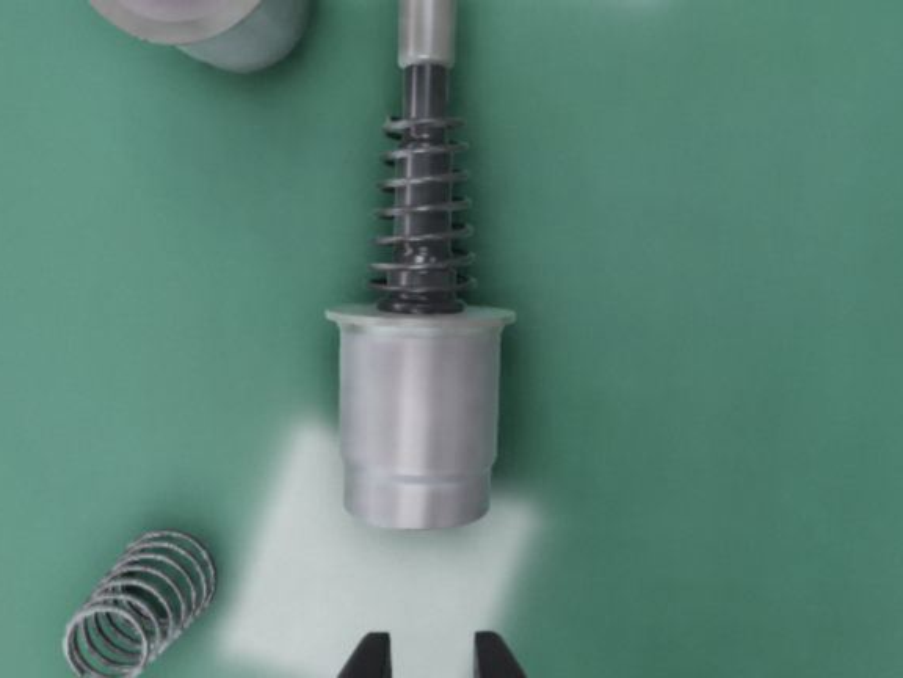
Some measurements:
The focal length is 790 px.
1. Give the two-axis move, ignoring depth, that centers the gripper on the coil spring at 383,287. (in metres)
Left 0.008 metres / up 0.040 metres
2. The coil spring at 383,287: still ahead of the fingertips after they advance 0.05 metres in the direction they face? (yes/no)
No
3. Determine the lateral and vertical displacement of the end effector required to align it with the cylinder at 438,471 in the gripper frame. (in metres)
Right 0.001 metres / up 0.016 metres
4. What move in the plane normal to the approach direction makes the tool tip face the surface at 398,377 head-on (metres)?
Left 0.005 metres / up 0.030 metres
5. Does reaching the surface at 704,600 mean moving the hand left or right?
Right
